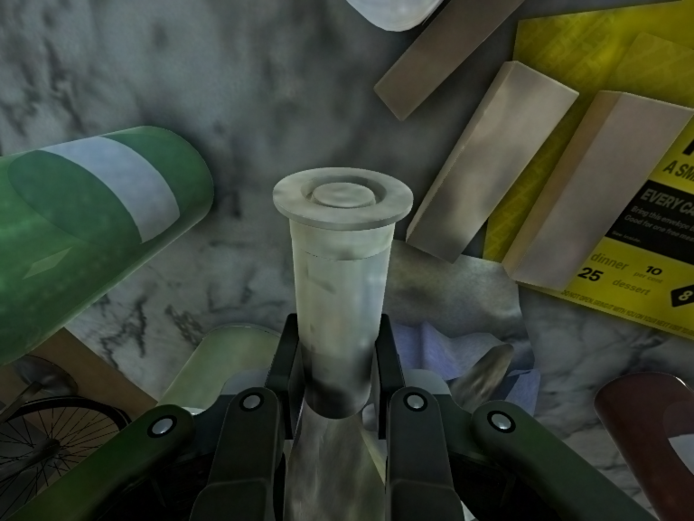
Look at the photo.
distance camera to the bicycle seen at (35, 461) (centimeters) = 133.9
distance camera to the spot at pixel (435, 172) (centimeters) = 13.8
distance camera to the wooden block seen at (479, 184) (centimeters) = 12.2
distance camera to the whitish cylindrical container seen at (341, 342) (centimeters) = 9.0
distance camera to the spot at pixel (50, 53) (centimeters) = 13.3
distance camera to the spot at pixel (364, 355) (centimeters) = 9.8
